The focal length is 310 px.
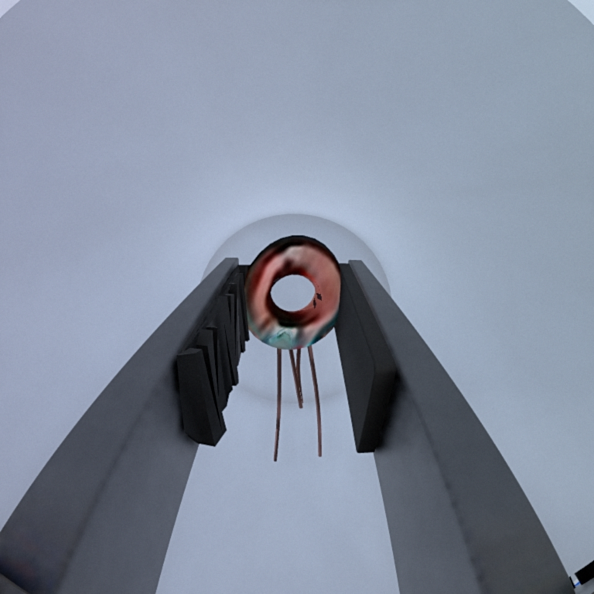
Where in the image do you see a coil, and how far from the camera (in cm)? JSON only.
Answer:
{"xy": [318, 316], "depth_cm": 7.9}

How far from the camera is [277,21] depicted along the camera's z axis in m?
0.019

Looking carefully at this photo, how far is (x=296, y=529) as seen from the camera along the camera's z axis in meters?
0.082

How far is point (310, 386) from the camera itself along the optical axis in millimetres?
153

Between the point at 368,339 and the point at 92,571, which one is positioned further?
the point at 368,339

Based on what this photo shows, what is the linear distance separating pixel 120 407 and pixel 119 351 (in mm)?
65

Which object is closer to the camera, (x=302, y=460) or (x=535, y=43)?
(x=535, y=43)

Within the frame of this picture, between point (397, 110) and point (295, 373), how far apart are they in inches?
3.20

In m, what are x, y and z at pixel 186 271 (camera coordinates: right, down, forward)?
(-0.045, -0.010, 0.119)

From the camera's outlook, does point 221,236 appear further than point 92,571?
Yes

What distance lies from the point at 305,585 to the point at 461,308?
3.72 inches

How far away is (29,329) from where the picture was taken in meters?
0.045

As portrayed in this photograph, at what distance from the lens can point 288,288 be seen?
0.143 metres

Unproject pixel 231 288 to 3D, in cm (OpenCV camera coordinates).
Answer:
(-1.4, -0.2, 6.4)

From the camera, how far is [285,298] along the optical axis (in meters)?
0.144

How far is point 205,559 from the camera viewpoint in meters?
0.064

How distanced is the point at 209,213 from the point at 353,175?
0.047 metres

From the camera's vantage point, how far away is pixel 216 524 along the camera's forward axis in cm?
7.8
